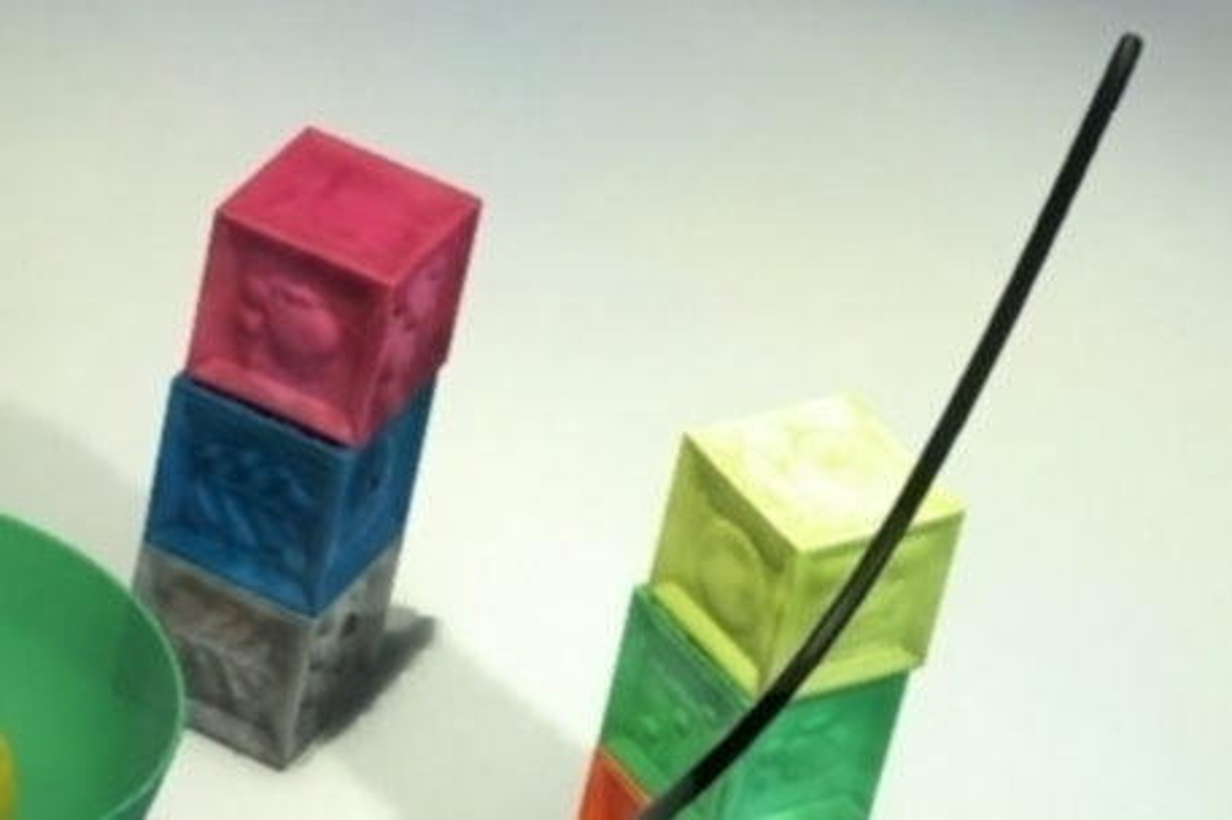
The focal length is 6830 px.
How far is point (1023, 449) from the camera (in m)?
2.063
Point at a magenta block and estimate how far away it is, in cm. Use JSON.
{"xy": [330, 279], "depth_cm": 178.6}
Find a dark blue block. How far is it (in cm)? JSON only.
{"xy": [338, 500], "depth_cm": 180.5}
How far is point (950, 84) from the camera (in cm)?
223.2
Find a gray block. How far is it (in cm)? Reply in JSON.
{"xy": [284, 675], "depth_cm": 184.4}
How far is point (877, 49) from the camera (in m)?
2.241
